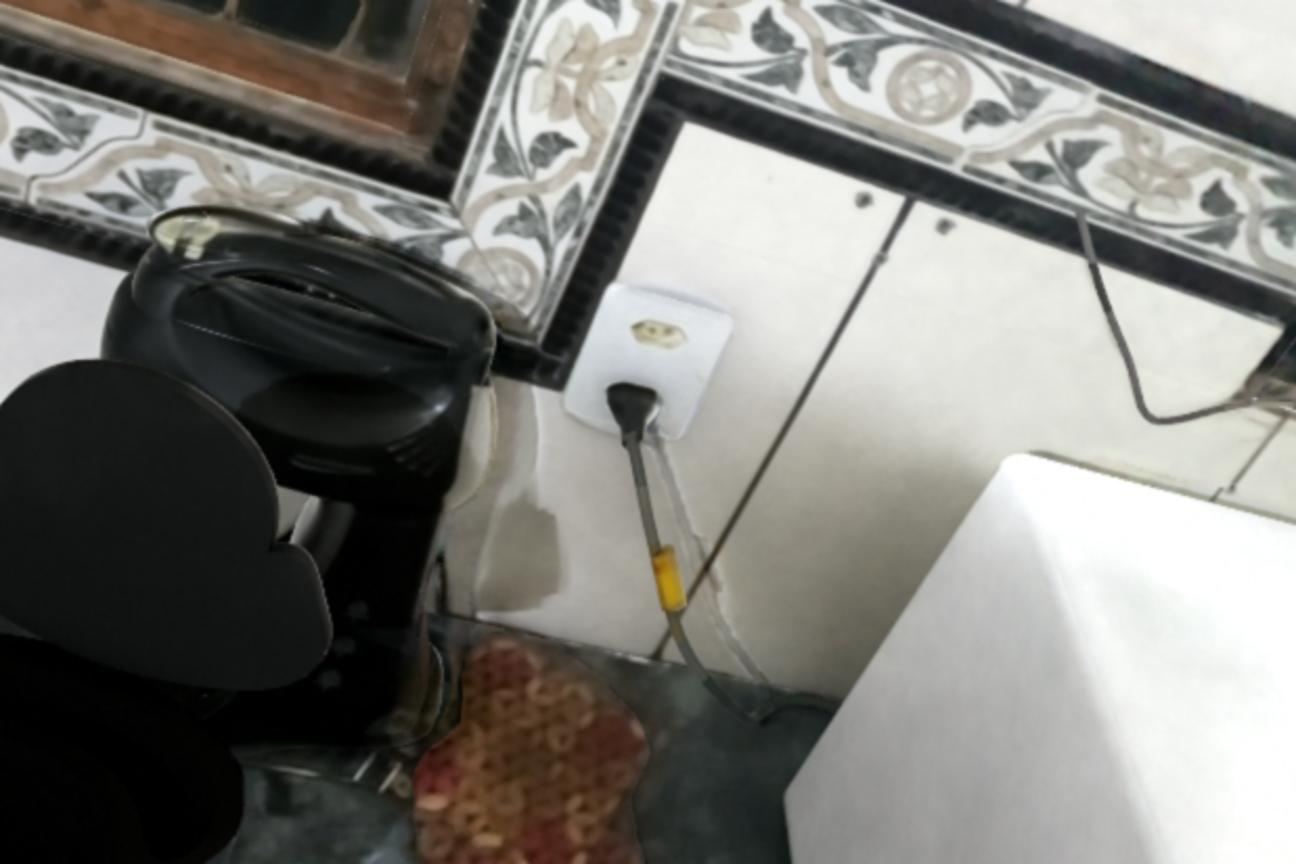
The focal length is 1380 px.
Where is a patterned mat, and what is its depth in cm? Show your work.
Position in the image: (551, 756)
Opposite edges: (423, 757), (649, 757)
Apparent size = 649 - 423 = 226 px
True size ≈ 16.4 cm
Distance = focal length · true size / apparent size = 1380 · 16.4 / 226 = 100.1 cm
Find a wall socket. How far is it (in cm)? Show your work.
Position in the image: (685, 337)
Opposite edges: (586, 337), (703, 387)
Apparent size = √((703 - 586)² + (387 - 337)²) = 127 px
True size ≈ 8.7 cm
Distance = focal length · true size / apparent size = 1380 · 8.7 / 127 = 94.5 cm
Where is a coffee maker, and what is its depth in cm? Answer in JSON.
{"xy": [9, 735], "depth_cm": 57.0}
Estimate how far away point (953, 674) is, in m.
0.82
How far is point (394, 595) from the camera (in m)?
0.87
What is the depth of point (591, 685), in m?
1.03
